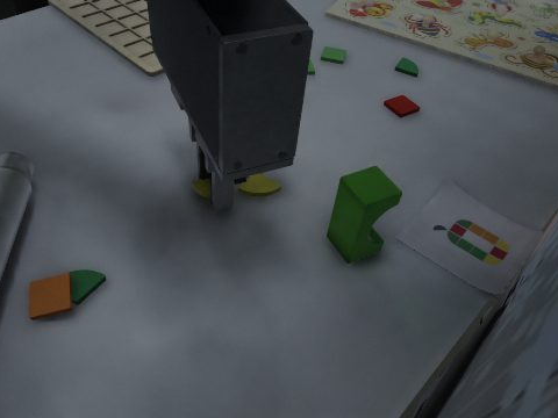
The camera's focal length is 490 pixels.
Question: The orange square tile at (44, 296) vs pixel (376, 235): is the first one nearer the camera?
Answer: yes

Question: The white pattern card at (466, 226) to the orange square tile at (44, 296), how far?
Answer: 308 mm

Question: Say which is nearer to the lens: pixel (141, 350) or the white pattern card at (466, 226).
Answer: pixel (141, 350)

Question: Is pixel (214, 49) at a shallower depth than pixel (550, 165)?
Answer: yes

